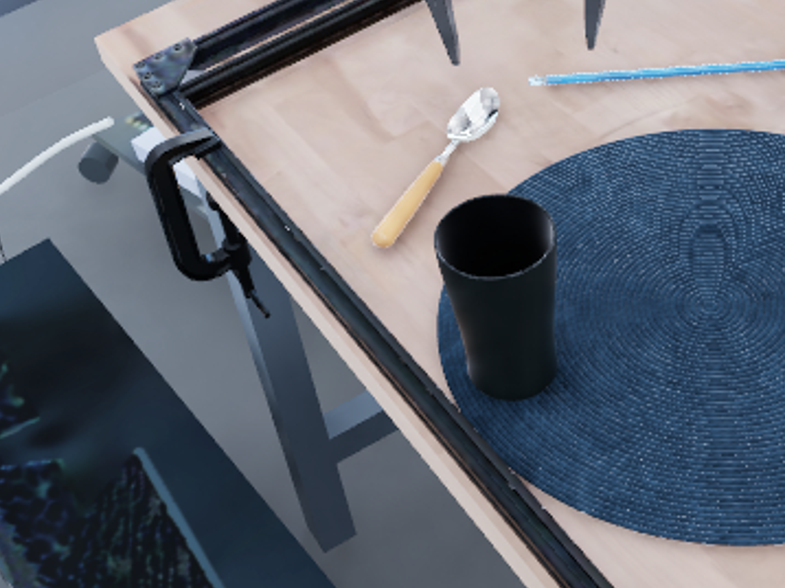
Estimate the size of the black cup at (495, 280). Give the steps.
Physical span: about 14.1 cm
Edge pixels: (494, 193), (498, 399)
Span in pixels = sqrt((498 - 494)^2 + (399 - 193)^2) = 206 px
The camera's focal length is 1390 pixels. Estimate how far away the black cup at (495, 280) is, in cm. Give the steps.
Depth = focal length * physical span / span in pixels = 1390 * 14.1 / 206 = 95.1 cm
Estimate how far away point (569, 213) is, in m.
1.06
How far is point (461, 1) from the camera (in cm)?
130.6
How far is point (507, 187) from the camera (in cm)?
110.1
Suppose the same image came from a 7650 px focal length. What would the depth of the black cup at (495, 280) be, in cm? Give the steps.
Depth = focal length * physical span / span in pixels = 7650 * 14.1 / 206 = 523.6 cm
